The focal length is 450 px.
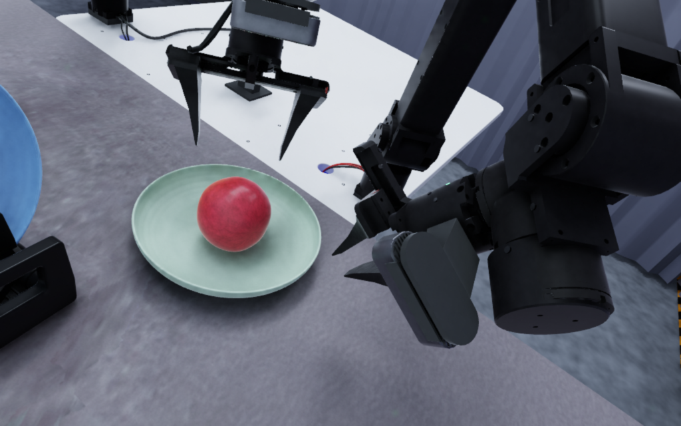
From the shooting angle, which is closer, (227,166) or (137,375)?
(137,375)

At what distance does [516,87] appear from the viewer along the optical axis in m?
2.139

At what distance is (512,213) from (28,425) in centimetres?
36.4

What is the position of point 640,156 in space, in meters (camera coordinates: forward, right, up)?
(0.222, 0.148, 0.028)

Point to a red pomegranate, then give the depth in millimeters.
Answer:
[219, 215], 441 millimeters

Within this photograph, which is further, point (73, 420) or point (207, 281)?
point (207, 281)

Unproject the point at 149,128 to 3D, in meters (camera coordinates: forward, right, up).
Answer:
(0.626, -0.265, 0.118)

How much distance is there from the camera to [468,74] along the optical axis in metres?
0.474

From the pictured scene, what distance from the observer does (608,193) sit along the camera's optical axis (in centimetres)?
27.2

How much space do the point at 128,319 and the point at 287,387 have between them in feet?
0.510

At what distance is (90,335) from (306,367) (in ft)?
0.621

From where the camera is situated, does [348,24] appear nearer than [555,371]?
No

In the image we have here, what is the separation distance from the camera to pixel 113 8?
80.3 centimetres

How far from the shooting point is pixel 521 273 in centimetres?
25.5

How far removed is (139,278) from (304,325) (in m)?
0.168

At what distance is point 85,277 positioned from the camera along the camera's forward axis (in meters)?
0.423

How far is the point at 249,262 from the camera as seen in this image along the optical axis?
487 millimetres

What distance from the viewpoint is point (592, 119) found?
219 millimetres
